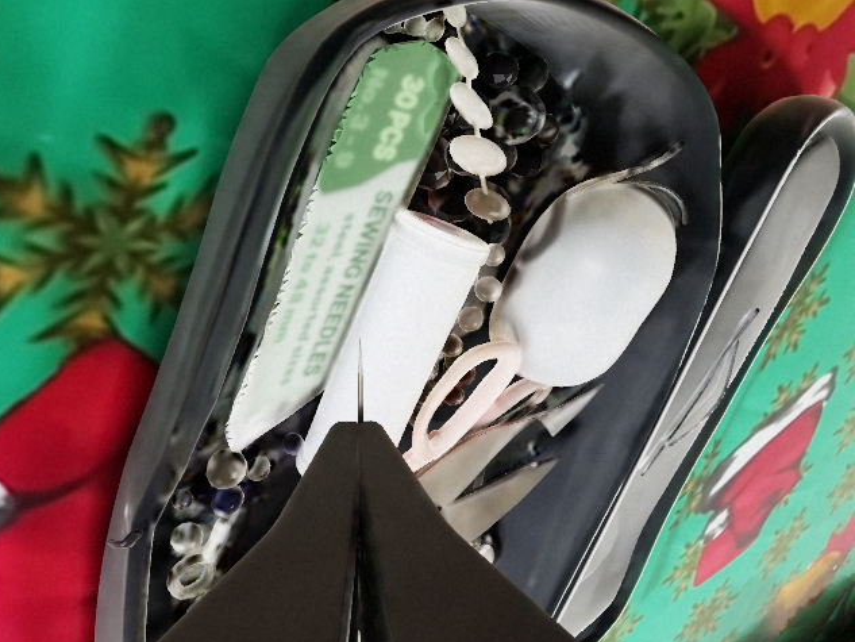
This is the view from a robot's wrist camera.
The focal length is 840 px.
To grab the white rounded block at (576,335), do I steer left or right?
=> Right
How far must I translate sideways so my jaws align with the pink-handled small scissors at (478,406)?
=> 2.8 centimeters right
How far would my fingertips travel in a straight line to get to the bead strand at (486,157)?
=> Approx. 6.2 centimeters
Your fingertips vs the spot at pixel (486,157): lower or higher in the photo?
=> Lower
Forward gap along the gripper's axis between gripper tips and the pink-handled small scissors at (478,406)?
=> Approx. 5.6 centimeters
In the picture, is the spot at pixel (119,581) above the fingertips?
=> No
